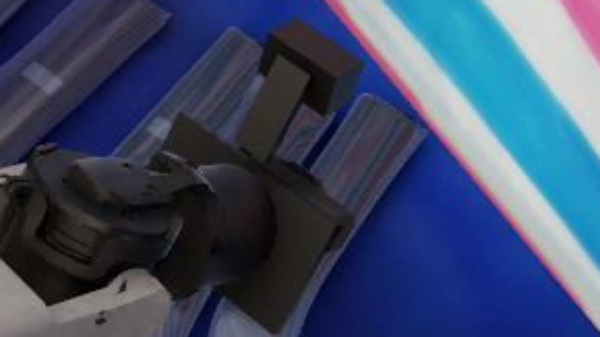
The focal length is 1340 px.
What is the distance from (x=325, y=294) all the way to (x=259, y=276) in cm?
14.0

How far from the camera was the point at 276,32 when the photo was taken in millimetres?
630

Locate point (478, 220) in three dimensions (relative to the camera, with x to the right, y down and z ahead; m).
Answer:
(0.109, 0.031, 0.811)

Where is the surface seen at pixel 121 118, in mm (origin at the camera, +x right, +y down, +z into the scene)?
(-113, -32, 852)

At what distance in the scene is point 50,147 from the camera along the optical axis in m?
0.551

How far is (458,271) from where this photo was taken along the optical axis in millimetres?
794

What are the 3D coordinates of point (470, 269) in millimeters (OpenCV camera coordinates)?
(102, 60, 794)

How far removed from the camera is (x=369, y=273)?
2.605 feet

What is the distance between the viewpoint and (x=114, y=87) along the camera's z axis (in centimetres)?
86.4

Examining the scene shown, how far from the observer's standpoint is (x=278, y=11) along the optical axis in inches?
35.18

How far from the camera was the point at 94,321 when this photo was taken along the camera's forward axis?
50.8cm

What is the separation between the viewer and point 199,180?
57.0cm

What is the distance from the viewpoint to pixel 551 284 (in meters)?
0.789
